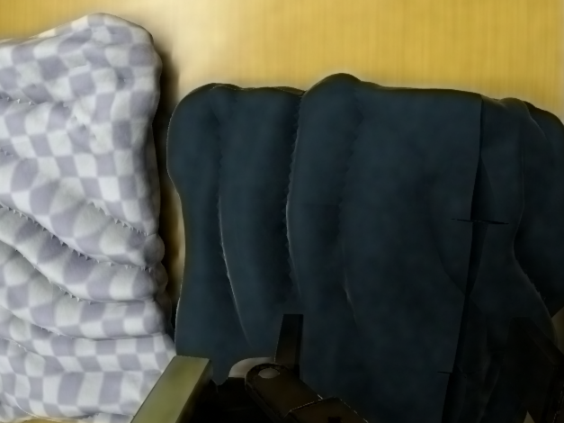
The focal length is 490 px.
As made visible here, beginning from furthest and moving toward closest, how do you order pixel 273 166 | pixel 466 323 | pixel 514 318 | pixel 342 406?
pixel 273 166 → pixel 466 323 → pixel 514 318 → pixel 342 406

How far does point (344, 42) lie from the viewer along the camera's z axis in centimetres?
25.2

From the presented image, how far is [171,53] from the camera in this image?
0.258 metres

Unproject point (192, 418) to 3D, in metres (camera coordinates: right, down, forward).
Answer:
(-0.020, 0.044, 0.098)

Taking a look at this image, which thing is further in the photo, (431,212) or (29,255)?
(29,255)

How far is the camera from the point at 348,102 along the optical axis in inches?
8.27

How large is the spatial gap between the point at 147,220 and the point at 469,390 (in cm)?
17.7

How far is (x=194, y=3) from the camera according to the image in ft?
0.827

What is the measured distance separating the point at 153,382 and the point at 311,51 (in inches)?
8.04

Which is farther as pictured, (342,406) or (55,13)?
(55,13)

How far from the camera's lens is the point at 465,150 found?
0.604ft

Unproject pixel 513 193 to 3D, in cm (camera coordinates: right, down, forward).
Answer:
(8.9, -0.9, 17.5)

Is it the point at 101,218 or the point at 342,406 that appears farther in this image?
the point at 101,218

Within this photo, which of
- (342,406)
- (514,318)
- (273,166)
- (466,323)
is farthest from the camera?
(273,166)

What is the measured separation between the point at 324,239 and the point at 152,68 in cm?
12.3

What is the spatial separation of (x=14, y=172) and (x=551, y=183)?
0.881 ft

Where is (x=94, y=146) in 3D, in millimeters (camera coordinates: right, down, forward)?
(-93, -34, 232)

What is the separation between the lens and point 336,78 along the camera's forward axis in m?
0.219

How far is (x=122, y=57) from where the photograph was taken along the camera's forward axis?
0.227 meters

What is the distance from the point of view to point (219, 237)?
0.246m

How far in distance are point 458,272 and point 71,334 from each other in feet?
0.685

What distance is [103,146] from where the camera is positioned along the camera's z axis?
23.3 centimetres

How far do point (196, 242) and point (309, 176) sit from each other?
0.071 metres
